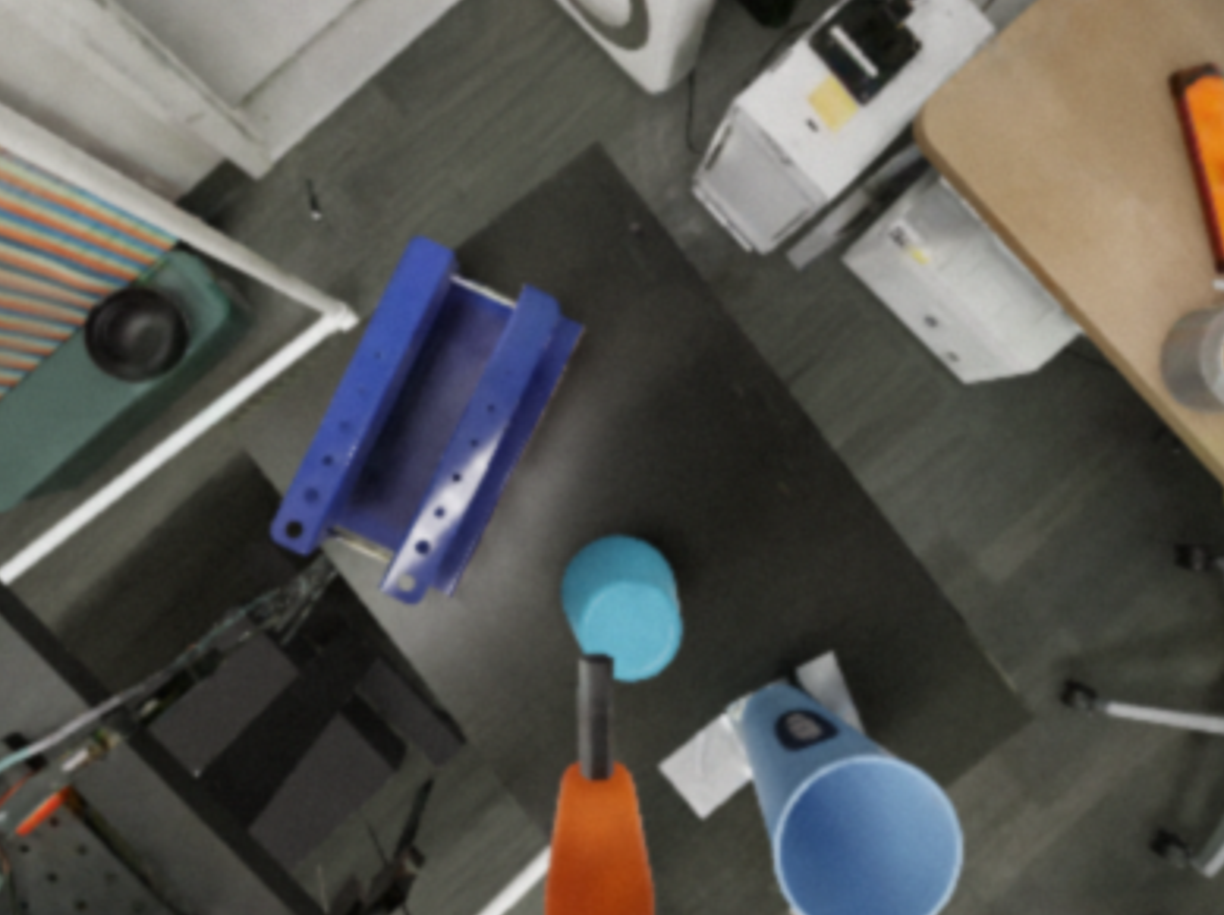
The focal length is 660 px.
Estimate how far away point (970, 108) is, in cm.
69.8
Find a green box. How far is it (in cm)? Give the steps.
Position in the image: (7, 451)
Opposite edges: (63, 344), (141, 433)
Apparent span = √((141 - 63)² + (433 - 344)²) = 118 px
Real span ≈ 22.9 cm
Distance = focal length × real span / apparent span = 660 × 22.9 / 118 = 128.1 cm
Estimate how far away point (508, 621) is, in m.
0.448
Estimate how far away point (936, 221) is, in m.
1.206
